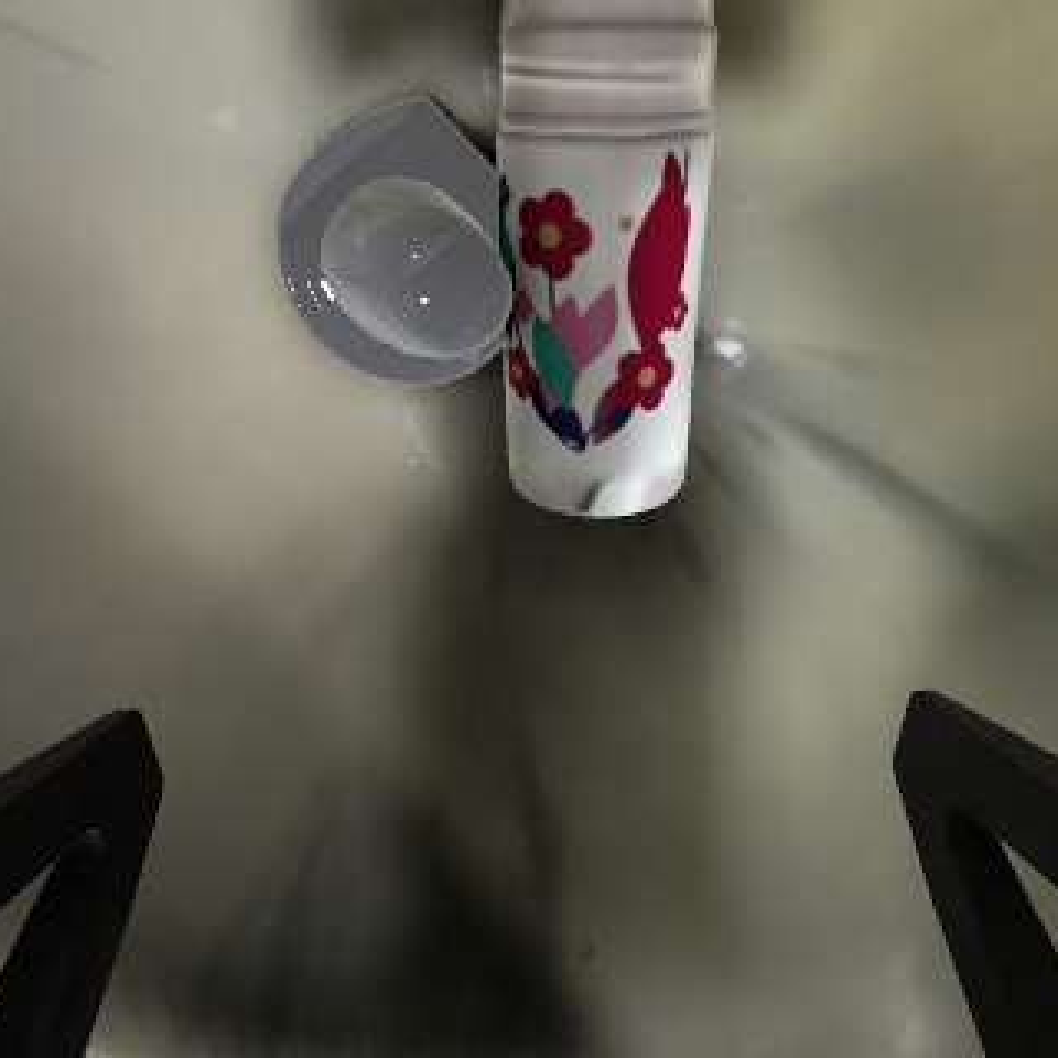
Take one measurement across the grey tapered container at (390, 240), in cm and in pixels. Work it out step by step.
Actual size ≈ 9.8 cm
Edge pixels: (375, 112), (408, 383)
Apparent size = sqrt((408 - 375)^2 + (383 - 112)^2) = 273 px
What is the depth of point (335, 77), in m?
0.288
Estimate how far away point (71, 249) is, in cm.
26.9
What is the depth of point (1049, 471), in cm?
30.1
